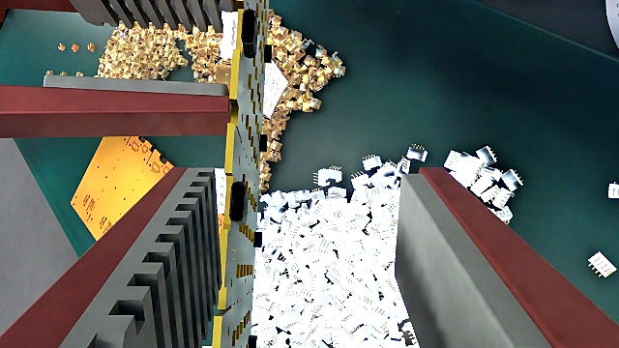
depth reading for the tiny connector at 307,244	0.30 metres
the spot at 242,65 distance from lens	0.11 metres
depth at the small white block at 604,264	0.22 metres
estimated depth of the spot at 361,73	0.32 metres
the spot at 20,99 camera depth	0.10 metres
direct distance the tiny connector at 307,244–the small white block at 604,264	0.16 metres
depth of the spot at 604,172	0.23 metres
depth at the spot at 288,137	0.34 metres
